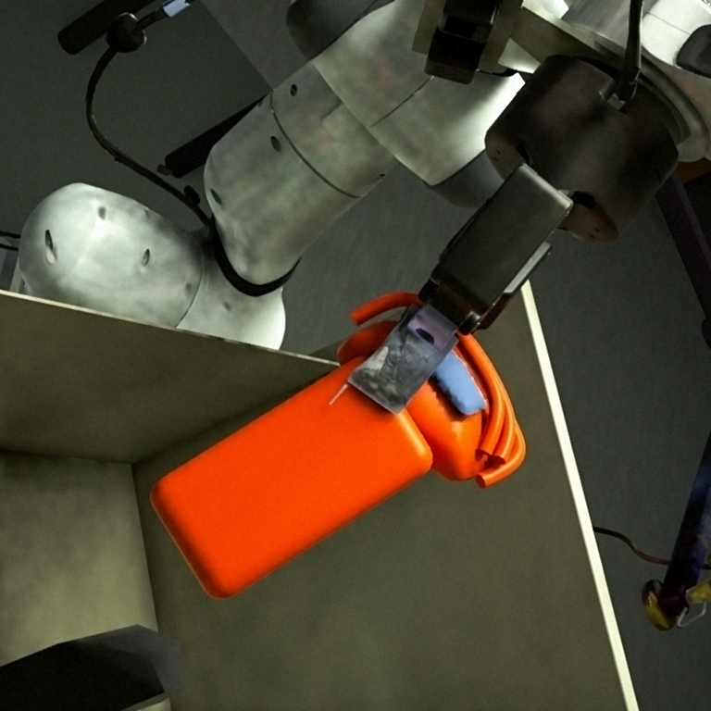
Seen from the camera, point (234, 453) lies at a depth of 68.9 centimetres.
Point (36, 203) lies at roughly 191.4 centimetres from the camera.
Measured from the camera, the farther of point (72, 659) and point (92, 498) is point (92, 498).
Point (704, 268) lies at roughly 175.8 centimetres from the camera.
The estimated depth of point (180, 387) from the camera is 92.5 centimetres.
